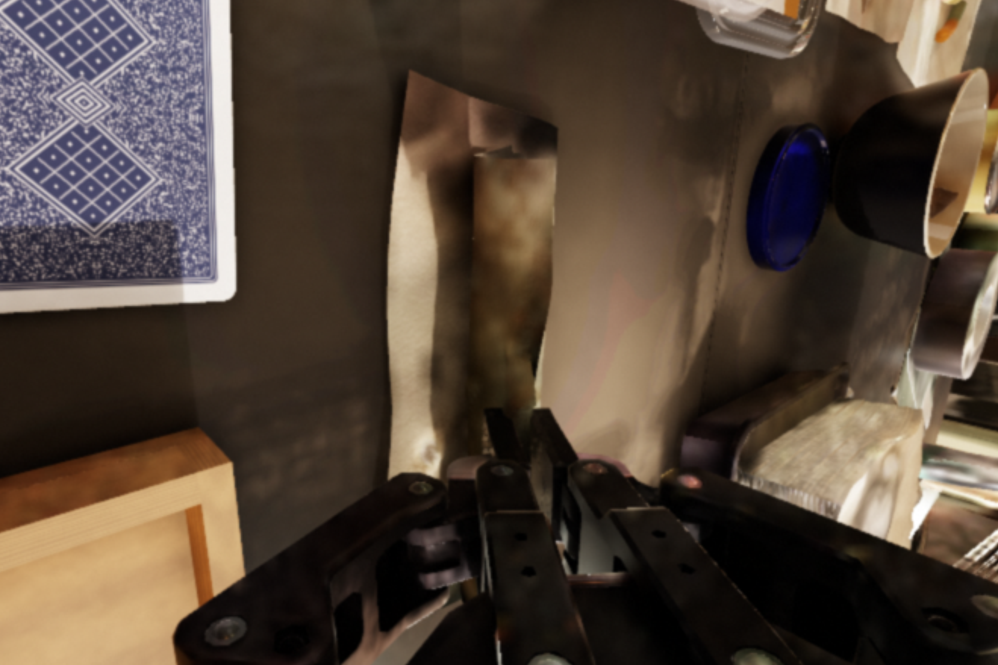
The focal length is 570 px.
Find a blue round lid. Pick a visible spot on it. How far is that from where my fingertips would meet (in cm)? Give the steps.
Where the fingertips would meet: at (515, 438), depth ≈ 17.1 cm
Blue round lid: at (773, 203), depth ≈ 32.7 cm
Ahead = object depth - fingertip depth = 32.7 - 17.1 = 15.6 cm
Right of the fingertips ≈ 17.2 cm
Down from the fingertips ≈ -10.9 cm
Straight-line distance = sqrt(ahead^2 + right^2 + down^2) = sqrt(15.6^2 + 17.2^2 + (-10.9)^2) = 25.7 cm
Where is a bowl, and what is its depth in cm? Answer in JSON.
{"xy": [876, 206], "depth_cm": 35.8}
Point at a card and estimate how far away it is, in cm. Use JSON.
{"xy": [70, 173], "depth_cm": 12.1}
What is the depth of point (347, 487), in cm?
18.9
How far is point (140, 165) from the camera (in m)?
0.129
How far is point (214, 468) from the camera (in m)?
0.131
